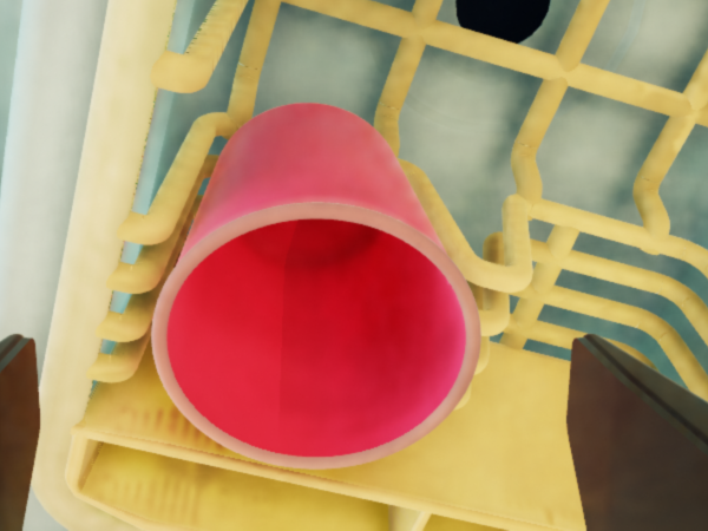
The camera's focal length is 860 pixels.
Operator: width check, the red cup located at (326, 364) vs 9.9 centimeters: is it wider
Robot: nope
Operator: Where along the depth axis is the red cup located at (326, 364), counting from the camera in cm?
Robot: 14 centimeters
